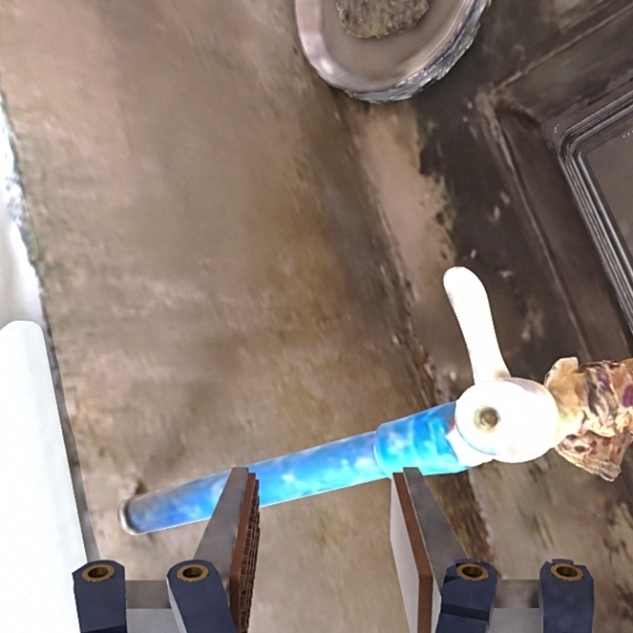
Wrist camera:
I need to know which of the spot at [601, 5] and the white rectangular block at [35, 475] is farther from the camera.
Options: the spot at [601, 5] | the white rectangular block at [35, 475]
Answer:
the spot at [601, 5]
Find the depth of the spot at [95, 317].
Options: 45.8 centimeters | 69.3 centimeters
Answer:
45.8 centimeters
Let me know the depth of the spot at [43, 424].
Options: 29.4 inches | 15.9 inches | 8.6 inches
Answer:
15.9 inches
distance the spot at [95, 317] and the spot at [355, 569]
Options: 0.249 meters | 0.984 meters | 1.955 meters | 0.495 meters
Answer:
0.249 meters
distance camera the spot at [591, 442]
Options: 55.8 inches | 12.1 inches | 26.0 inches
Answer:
12.1 inches
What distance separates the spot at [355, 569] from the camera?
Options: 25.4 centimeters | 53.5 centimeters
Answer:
53.5 centimeters
